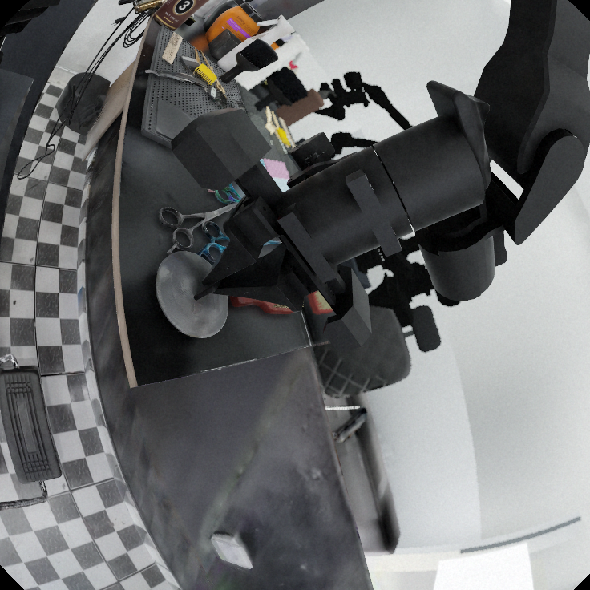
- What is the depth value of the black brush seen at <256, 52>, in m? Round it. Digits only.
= 0.41
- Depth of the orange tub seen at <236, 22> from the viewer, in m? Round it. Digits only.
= 0.47
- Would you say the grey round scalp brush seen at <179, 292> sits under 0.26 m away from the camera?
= Yes.
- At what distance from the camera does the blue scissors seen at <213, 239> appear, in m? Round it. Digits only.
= 0.29
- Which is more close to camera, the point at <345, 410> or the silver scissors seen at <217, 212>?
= silver scissors seen at <217, 212>
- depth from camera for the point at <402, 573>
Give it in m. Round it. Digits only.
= 0.28
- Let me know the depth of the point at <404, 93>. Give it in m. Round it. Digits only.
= 0.35
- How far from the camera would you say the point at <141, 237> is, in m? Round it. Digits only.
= 0.21
